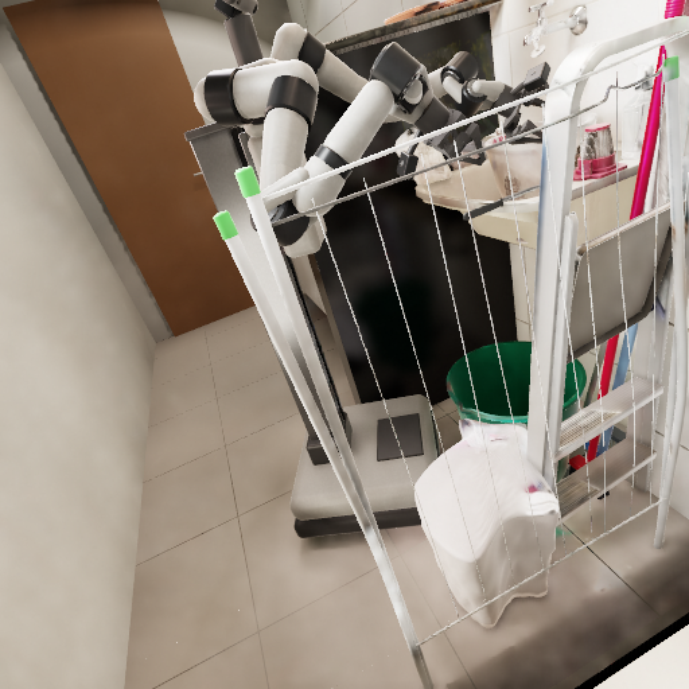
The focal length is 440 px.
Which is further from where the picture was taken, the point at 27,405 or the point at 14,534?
the point at 27,405

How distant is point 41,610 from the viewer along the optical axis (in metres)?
1.002

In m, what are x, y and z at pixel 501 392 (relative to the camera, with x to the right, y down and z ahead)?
(0.555, 0.169, 1.542)

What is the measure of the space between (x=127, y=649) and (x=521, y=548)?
1.156m

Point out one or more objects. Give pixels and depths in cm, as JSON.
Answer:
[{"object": "drying rack", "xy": [357, 491], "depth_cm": 70.1}]

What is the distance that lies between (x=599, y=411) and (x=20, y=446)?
4.873 feet

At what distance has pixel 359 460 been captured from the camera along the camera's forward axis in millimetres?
1411

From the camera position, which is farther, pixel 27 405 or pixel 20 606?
pixel 27 405

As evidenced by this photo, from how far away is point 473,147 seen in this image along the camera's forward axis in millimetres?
1411

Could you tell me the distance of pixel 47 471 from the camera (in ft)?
4.121

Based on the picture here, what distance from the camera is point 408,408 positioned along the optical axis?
5.155 feet

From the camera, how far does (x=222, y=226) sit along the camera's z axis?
50.5 centimetres

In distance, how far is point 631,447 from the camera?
117.3 cm

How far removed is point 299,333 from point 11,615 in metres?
0.933

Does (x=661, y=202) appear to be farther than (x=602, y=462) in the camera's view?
No

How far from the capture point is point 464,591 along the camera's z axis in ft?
3.267

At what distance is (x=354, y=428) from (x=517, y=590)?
0.688 meters

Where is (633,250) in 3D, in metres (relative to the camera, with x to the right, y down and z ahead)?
(0.531, -0.172, 0.802)
